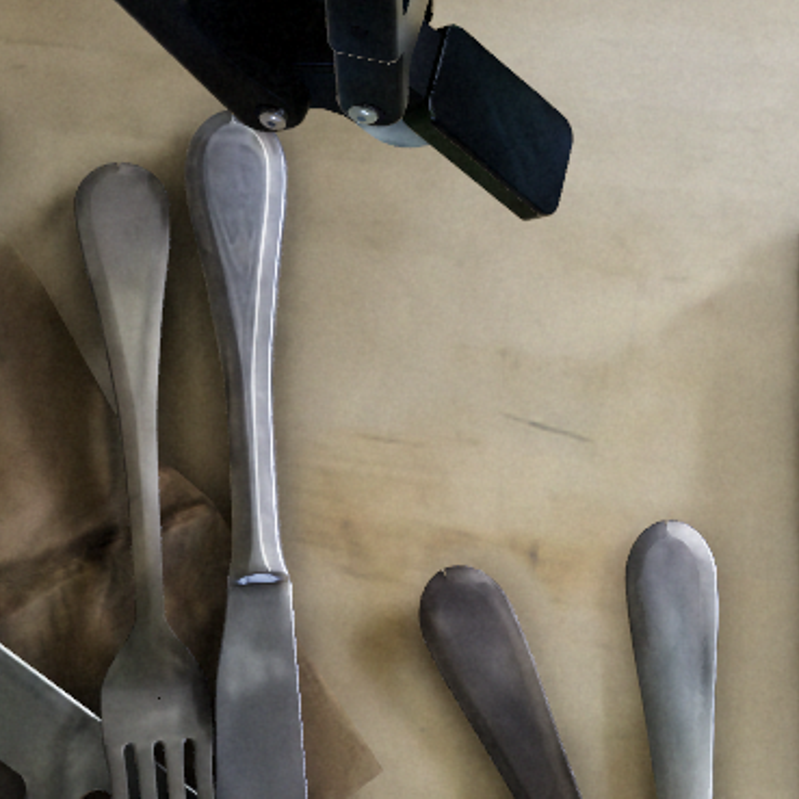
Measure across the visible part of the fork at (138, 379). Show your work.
Actual span ≈ 14.7 cm
Endpoints: (127, 162), (157, 742)
Span in the image = √((157 - 127)² + (742 - 162)²) = 581 px
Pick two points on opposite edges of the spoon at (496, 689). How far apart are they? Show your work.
Actual span ≈ 2.0 cm
Endpoints: (459, 706), (538, 672)
Span in the image = √((538 - 459)² + (706 - 672)²) = 86 px
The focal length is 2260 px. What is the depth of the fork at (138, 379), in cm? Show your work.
Depth = focal length · actual span / span in the image = 2260 · 14.7 / 581 = 57.2 cm
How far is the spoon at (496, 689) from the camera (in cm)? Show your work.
Depth = focal length · actual span / span in the image = 2260 · 2.0 / 86 = 52.6 cm
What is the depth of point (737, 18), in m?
0.58
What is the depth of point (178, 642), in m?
0.54
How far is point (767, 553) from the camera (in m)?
0.54
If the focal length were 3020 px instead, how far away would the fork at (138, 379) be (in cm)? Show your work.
Depth = focal length · actual span / span in the image = 3020 · 14.7 / 581 = 76.4 cm
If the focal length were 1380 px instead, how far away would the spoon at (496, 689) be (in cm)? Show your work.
Depth = focal length · actual span / span in the image = 1380 · 2.0 / 86 = 32.1 cm
